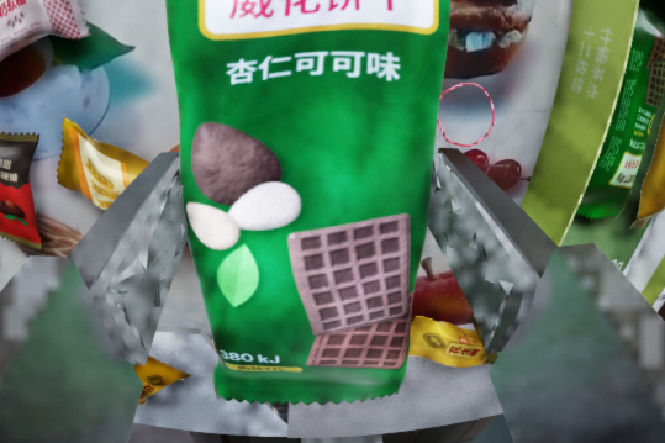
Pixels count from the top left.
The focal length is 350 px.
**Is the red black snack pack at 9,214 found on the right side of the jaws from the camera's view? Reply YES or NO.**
NO

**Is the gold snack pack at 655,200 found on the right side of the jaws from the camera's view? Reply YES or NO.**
YES

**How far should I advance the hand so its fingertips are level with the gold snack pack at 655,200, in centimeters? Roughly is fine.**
Around 5 cm to go.

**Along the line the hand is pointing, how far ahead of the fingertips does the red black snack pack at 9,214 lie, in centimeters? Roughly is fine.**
Looks like 6 cm.

